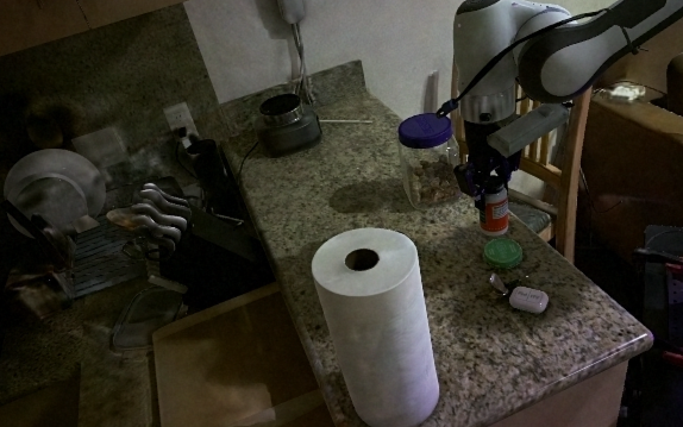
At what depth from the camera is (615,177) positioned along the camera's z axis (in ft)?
6.545

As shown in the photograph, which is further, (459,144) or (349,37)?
(459,144)

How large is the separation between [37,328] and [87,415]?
1.171 ft

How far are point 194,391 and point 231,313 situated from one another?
0.201 m

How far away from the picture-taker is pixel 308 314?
1.015 meters

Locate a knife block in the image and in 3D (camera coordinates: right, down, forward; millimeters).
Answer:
(213, 245), at (-270, 68, 1156)

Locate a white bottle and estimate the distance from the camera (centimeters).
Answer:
(497,217), 96.3 centimeters

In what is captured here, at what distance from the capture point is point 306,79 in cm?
168.0

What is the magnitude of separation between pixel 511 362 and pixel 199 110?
116.7 cm

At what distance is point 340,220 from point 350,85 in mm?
662

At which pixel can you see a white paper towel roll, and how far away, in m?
(401, 391), 0.732 m

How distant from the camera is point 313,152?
4.960 ft

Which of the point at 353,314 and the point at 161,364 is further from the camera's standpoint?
the point at 161,364

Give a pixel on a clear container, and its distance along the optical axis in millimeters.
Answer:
(421, 188), 1165 millimeters

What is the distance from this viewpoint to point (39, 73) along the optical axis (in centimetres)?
143.2

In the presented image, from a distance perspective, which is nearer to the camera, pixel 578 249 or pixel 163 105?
pixel 163 105

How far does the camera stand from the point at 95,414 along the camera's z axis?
106.9 cm

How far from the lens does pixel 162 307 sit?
50.51 inches

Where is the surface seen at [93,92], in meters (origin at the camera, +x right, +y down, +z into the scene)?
(-0.674, -0.330, 1.499)

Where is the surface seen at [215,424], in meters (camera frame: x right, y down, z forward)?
(-0.224, 0.377, 0.973)

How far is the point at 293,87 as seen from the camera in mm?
1679
